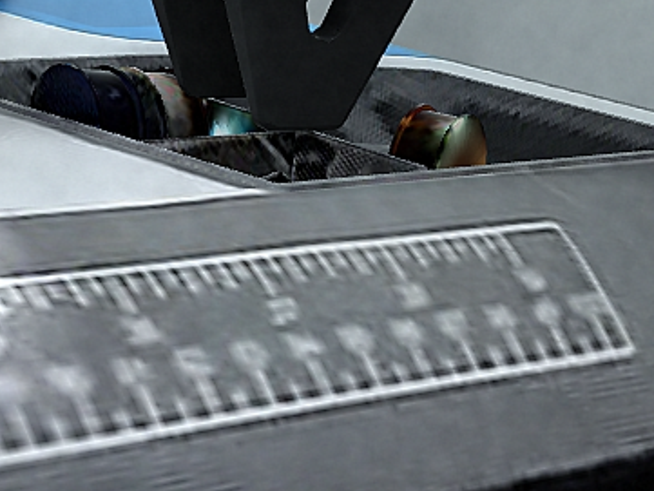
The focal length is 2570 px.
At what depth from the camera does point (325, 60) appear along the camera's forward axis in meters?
0.38

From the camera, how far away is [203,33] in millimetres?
401

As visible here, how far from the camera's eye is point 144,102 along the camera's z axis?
0.42 metres

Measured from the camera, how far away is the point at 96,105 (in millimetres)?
408

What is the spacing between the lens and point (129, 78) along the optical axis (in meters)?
0.42

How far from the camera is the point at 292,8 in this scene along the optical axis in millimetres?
375

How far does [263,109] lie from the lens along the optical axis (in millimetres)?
381

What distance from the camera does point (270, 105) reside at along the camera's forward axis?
14.99 inches

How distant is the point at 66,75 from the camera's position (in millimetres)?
415
